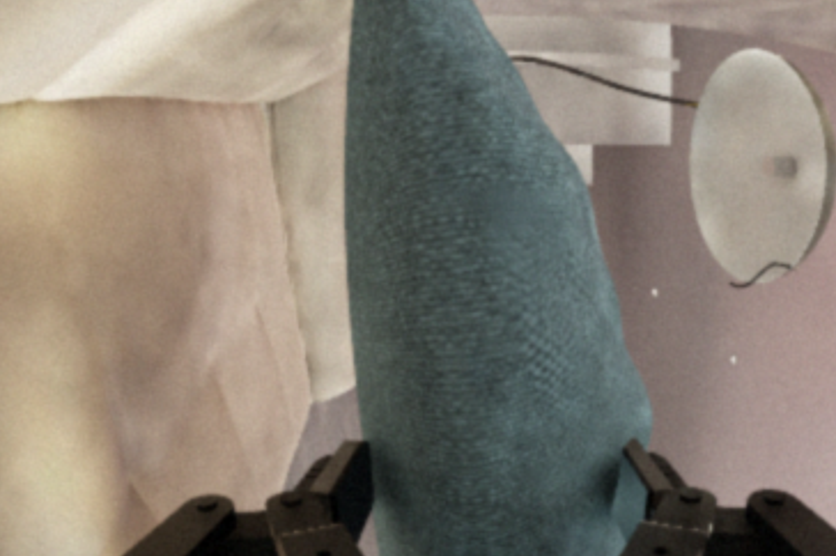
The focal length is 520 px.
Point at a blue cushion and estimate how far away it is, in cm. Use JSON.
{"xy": [474, 292], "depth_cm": 9.6}
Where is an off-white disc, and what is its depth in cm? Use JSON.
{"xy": [747, 118], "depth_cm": 85.5}
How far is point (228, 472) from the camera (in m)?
0.48
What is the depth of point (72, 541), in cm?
21.7
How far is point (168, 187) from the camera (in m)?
0.42
